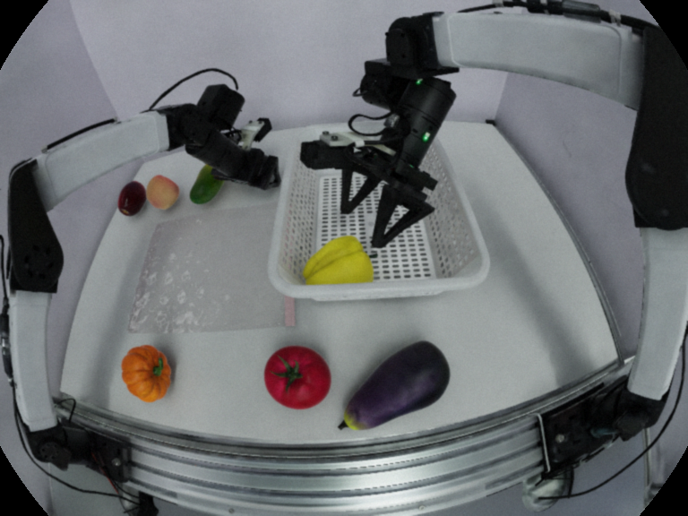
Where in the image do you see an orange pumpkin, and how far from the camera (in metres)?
[146,379], 0.265 metres

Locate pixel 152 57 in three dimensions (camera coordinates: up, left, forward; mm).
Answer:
(509, 486, 428)

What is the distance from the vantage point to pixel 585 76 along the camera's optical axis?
0.101 metres

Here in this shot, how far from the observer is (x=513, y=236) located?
436 millimetres

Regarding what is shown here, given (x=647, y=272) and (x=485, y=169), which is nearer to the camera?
(x=647, y=272)

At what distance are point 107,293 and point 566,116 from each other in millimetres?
1069

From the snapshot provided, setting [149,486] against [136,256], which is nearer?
[149,486]

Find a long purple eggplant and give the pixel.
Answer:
(394, 398)

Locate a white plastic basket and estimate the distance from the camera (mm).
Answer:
[385,287], 280 mm

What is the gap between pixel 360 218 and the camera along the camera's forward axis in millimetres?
466

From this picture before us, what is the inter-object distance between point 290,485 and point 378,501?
0.354ft

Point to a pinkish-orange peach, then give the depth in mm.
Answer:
(162, 196), 479 mm

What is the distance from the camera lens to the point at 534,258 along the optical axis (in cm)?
40.7

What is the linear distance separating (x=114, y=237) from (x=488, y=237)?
829 millimetres

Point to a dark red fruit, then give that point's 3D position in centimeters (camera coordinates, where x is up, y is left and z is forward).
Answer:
[129,202], at (13.0, 50.0, 48.1)

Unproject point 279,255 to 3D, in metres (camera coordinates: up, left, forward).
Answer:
(0.003, 0.077, 0.313)

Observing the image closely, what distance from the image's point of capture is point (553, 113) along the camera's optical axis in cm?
43.8

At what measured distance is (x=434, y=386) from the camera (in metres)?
0.251

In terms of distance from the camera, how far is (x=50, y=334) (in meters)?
0.308

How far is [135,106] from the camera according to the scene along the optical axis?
52.4 cm

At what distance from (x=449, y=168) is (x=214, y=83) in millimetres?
608

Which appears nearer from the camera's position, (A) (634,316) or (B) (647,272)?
(B) (647,272)

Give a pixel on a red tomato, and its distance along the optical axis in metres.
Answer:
(297, 378), 0.276 metres
